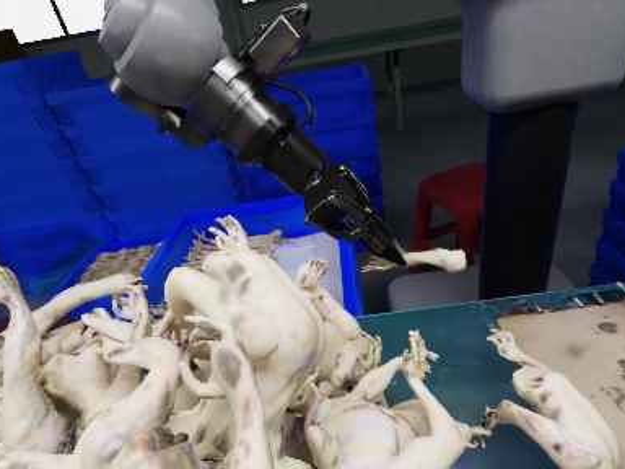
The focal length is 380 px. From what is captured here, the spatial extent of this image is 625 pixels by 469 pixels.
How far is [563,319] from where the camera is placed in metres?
0.34

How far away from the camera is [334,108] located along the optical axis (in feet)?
4.64

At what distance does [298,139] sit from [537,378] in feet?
0.86

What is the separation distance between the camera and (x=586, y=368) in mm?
296

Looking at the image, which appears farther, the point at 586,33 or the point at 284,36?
the point at 586,33

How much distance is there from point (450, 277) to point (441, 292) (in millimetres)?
68

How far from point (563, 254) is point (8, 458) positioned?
172.0 centimetres

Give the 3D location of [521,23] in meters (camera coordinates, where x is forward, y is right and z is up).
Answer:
(0.469, 0.263, 0.265)

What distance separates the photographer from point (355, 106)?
1408 millimetres

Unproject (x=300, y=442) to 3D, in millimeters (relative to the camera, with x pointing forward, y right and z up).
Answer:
(239, -7, -129)

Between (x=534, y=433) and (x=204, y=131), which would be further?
(x=204, y=131)

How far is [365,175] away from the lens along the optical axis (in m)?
1.53

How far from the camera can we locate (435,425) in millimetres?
181

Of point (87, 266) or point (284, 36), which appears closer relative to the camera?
point (284, 36)

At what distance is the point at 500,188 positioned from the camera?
633mm

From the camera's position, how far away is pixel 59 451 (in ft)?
0.60

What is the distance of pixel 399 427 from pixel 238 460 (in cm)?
12.0
